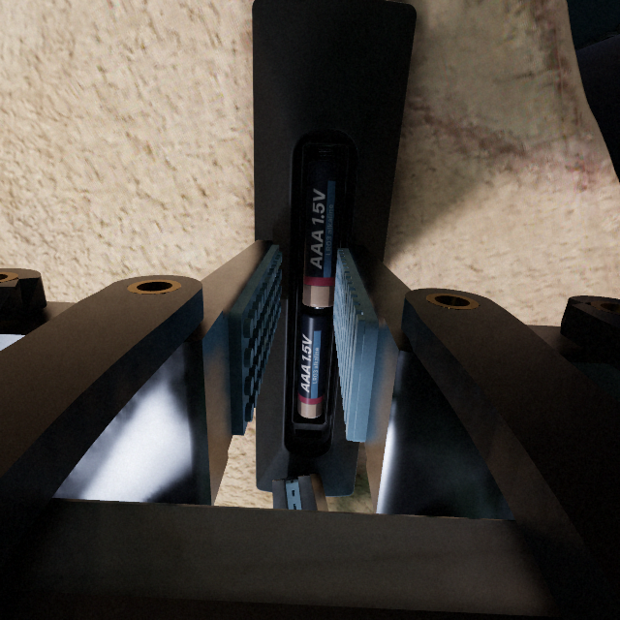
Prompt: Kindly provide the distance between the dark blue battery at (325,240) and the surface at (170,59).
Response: I'd say 7.1 centimetres.

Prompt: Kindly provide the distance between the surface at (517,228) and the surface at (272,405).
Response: I'd say 10.8 centimetres.

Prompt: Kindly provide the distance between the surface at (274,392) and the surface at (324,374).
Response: I'd say 2.0 centimetres.

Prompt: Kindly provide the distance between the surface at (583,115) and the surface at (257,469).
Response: I'd say 17.4 centimetres.

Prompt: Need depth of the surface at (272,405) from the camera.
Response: Approximately 14.3 centimetres.

